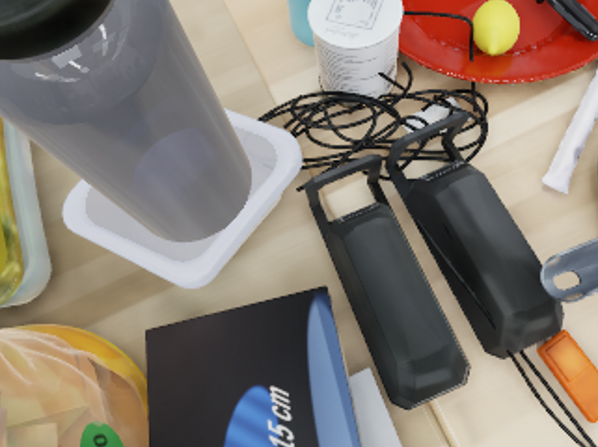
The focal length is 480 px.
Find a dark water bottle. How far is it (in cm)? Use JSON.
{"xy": [116, 101], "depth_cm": 19.4}
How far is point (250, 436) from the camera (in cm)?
28.4
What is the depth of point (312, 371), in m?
0.296
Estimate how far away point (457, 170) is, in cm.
35.1
